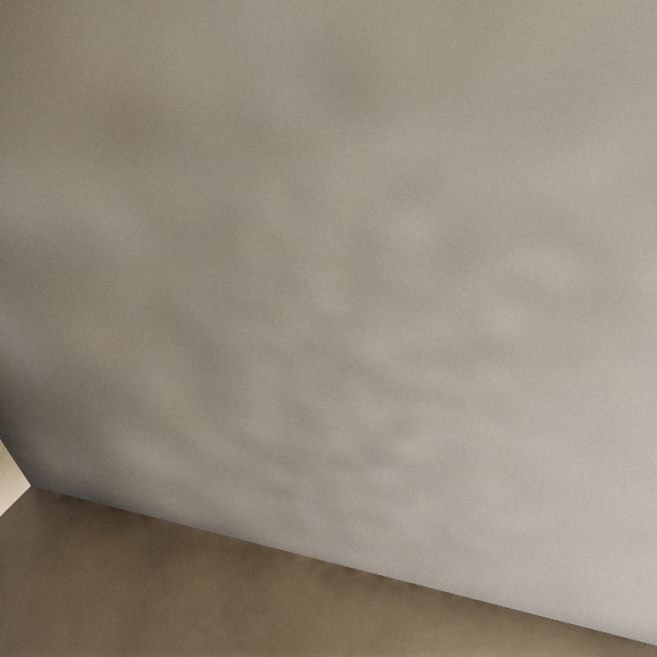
Input: From where the camera stands, is the surface at (532, 638) or the surface at (194, 553) closer? Answer in a sentence.
Output: Measured from the camera, the closer of the surface at (532, 638) and the surface at (194, 553) is the surface at (532, 638).
Input: How far are the surface at (296, 594) and the surface at (532, 638) from each other? Answer in a sentence.
Output: The Euclidean distance from the surface at (296, 594) to the surface at (532, 638) measures 1.08m.
Input: Estimate the distance between the camera and the surface at (187, 598). Answer in a sentence.
Output: The range from the camera to the surface at (187, 598) is 2.34m.
Input: What is the Euclidean distance between the surface at (194, 553) and the surface at (414, 649)? Answer in a sentence.
Output: distance from the surface at (194, 553) to the surface at (414, 649) is roughly 1.22m
